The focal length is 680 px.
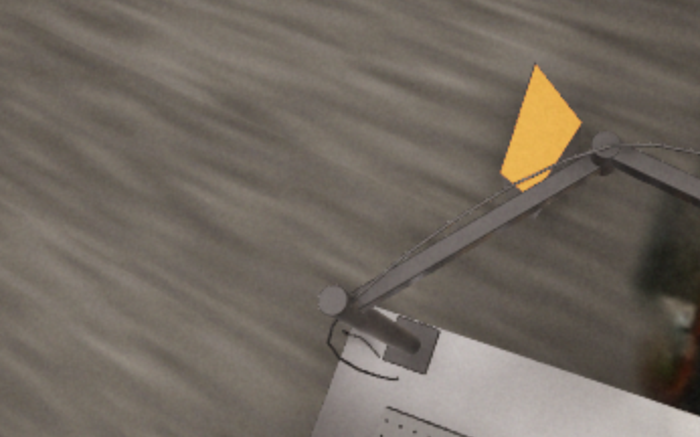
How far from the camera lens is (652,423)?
1027 mm

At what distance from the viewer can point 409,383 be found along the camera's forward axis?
115.7cm

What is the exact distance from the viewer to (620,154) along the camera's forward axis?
2.395 ft

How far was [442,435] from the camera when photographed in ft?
3.634

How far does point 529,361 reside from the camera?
1.109m

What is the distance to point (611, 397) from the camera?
105.5 centimetres

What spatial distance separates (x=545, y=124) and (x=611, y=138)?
3.398 ft

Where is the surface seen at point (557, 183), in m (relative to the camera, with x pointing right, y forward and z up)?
(0.245, 0.770, 0.041)

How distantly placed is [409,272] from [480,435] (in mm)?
446

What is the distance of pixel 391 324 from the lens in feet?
3.135

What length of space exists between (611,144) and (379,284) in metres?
0.311

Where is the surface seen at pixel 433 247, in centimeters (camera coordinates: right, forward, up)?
(10.1, 79.1, -3.4)

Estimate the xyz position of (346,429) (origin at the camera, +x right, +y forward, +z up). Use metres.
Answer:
(0.000, 1.166, -0.354)

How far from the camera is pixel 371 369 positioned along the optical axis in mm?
1183

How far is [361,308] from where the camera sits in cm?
79.8
